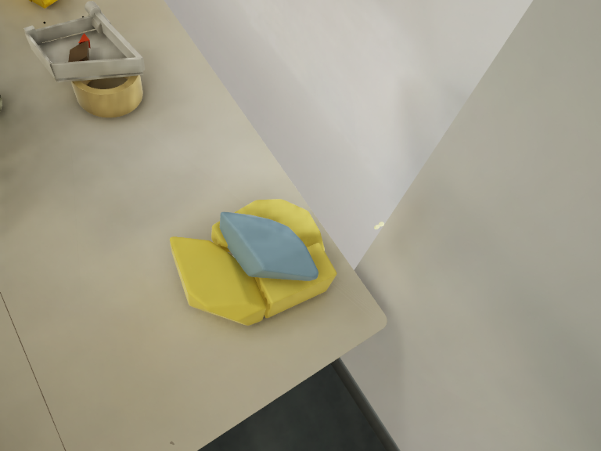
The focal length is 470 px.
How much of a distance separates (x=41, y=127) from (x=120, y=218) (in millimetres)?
190

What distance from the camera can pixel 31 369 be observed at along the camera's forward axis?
530 mm

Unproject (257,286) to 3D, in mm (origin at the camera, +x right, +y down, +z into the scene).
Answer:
(-52, 72, 564)

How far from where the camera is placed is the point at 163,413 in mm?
532

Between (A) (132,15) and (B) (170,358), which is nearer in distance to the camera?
(B) (170,358)

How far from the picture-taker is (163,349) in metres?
0.56

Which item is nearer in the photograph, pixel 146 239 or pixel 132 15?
pixel 146 239

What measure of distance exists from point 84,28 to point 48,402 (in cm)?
51.6

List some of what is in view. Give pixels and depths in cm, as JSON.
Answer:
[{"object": "blue block", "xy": [268, 254], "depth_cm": 51.2}, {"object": "yellow block", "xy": [207, 286], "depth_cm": 54.1}]

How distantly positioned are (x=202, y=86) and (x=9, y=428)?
20.99 inches

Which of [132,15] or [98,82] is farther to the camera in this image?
[132,15]

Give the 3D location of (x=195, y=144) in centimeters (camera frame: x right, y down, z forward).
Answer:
(-15.8, -12.2, 70.8)

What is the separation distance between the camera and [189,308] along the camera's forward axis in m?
0.59

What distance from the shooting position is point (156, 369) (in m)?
0.55

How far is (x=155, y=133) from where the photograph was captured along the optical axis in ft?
2.31

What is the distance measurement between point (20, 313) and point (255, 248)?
294 millimetres

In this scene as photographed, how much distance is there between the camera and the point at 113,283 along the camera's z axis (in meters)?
0.59

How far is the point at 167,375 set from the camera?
551 mm
